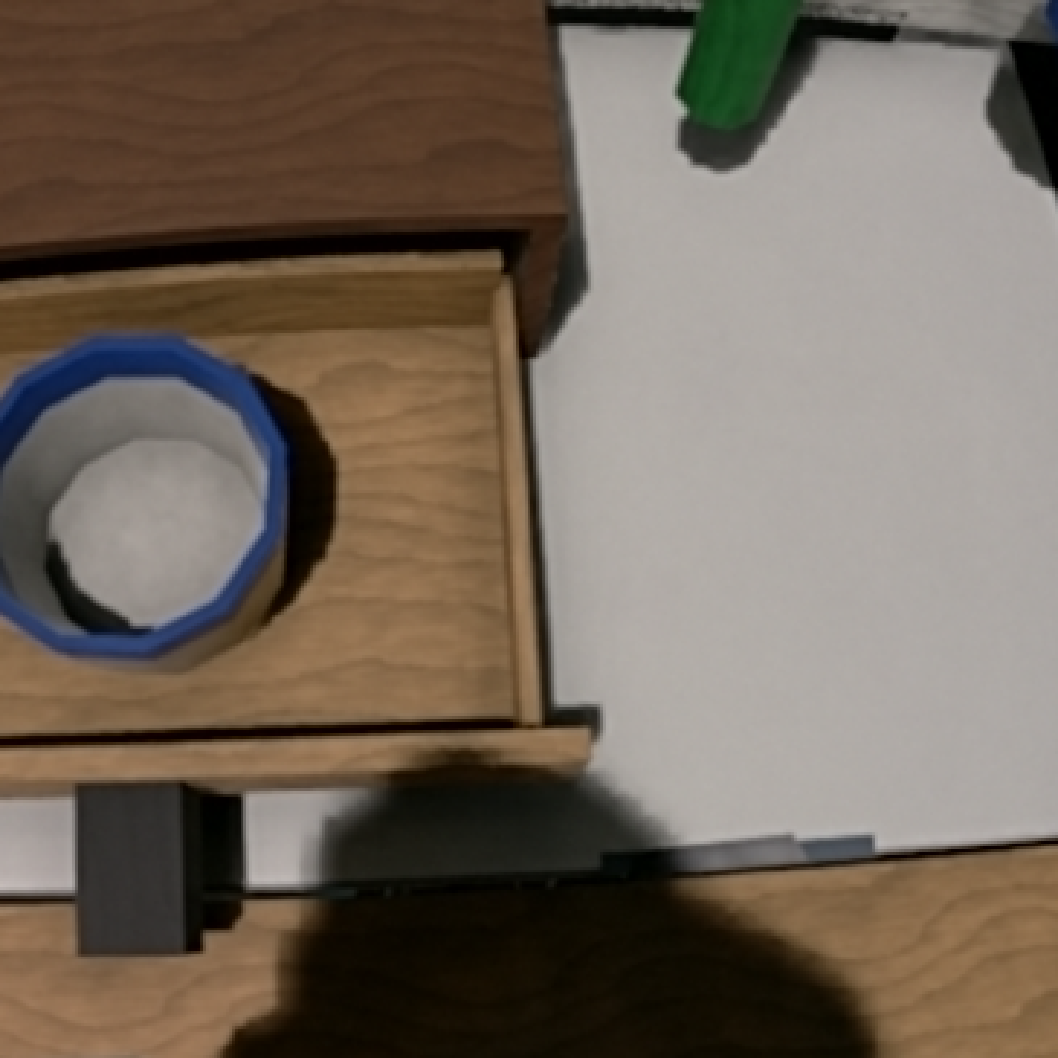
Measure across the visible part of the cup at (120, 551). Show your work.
True size ~ 4.9 cm
Opposite edges: (120, 336), (120, 671)
Size in the image = 671 - 336 = 335 px
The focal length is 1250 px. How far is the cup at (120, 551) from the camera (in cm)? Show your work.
Depth = focal length * true size / size in the image = 1250 * 4.9 / 335 = 18.3 cm
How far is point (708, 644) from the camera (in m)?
0.21
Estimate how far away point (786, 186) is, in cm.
22.5
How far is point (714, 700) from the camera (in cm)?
20.6
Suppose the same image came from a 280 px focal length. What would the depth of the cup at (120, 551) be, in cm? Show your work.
Depth = focal length * true size / size in the image = 280 * 4.9 / 335 = 4.1 cm
